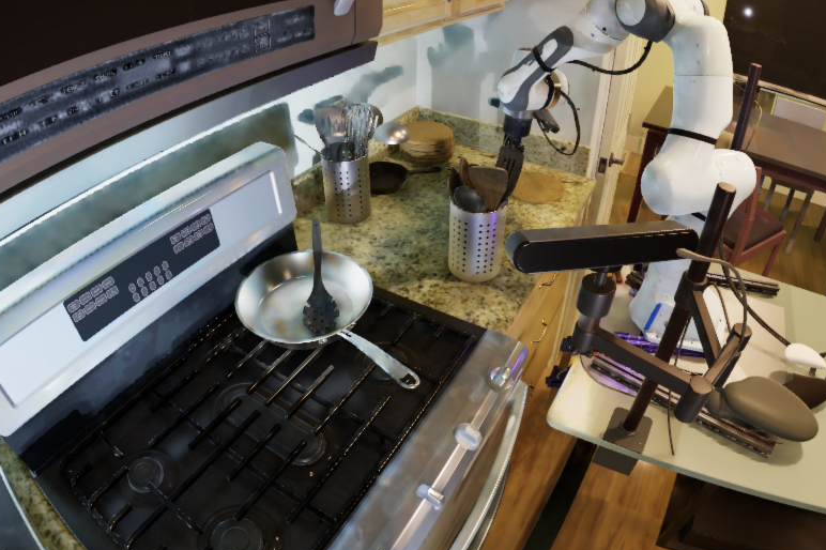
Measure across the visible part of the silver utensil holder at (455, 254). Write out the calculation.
True size ≈ 11.6 cm
Edges: (449, 238), (503, 240)
Size in the image = √((503 - 449)² + (240 - 238)²) = 54 px
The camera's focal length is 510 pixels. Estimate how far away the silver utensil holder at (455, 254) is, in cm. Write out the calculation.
Depth = focal length × true size / size in the image = 510 × 11.6 / 54 = 109.6 cm
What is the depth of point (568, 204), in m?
1.393
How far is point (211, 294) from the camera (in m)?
0.886
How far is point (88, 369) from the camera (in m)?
0.620
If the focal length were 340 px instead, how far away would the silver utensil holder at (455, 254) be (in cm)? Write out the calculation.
Depth = focal length × true size / size in the image = 340 × 11.6 / 54 = 73.0 cm
